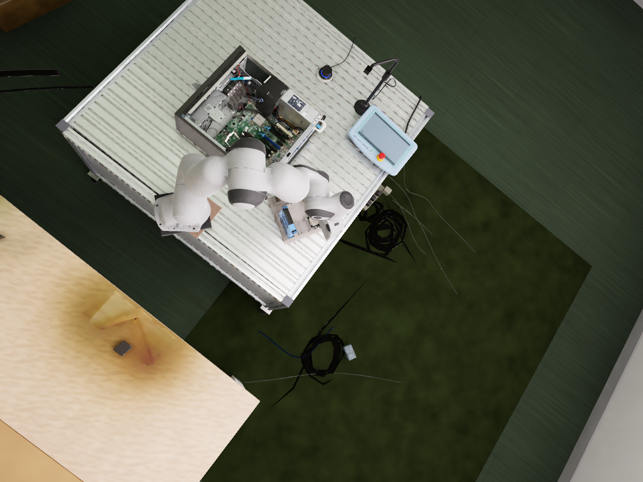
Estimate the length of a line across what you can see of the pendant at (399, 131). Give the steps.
Real size ≈ 29.3 cm
Edge pixels: (370, 106), (417, 146)
Apparent size = √((417 − 370)² + (146 − 106)²) = 62 px
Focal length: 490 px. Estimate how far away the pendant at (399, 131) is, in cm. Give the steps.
Distance = focal length × real size ÷ apparent size = 490 × 29.3 ÷ 62 = 231.6 cm
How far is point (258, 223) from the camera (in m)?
2.11
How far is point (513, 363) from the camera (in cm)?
311.1
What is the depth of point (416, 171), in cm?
316.5
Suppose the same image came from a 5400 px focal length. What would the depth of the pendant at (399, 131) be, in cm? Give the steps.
Distance = focal length × real size ÷ apparent size = 5400 × 29.3 ÷ 62 = 2551.9 cm
